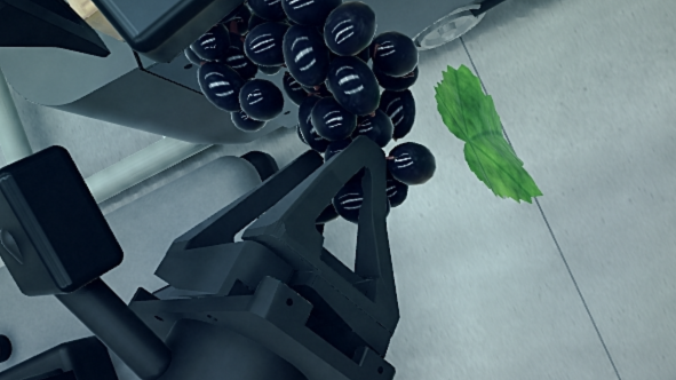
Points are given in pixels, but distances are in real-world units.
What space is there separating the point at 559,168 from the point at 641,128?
0.412ft

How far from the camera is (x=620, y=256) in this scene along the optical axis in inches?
40.11

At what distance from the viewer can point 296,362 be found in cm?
24.9

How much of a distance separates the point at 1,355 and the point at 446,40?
76.9cm

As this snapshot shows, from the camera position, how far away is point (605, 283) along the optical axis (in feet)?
3.354

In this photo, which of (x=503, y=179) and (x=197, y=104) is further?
(x=197, y=104)

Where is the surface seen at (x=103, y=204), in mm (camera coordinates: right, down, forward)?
(-399, 25, 1244)

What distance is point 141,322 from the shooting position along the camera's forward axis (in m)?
0.245

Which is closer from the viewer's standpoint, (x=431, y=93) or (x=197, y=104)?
(x=197, y=104)

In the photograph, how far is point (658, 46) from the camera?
3.348ft

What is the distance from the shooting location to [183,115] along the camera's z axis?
881 mm

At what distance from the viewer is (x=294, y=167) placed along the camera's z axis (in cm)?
32.2

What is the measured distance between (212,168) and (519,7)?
513 mm

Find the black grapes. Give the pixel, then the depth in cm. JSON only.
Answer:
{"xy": [331, 41], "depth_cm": 26.6}

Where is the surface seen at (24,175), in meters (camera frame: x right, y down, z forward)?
(-0.091, -0.004, 0.212)

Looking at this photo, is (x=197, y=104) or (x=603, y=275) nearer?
(x=197, y=104)

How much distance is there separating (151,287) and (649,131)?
73.1 cm

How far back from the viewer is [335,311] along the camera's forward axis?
0.851ft
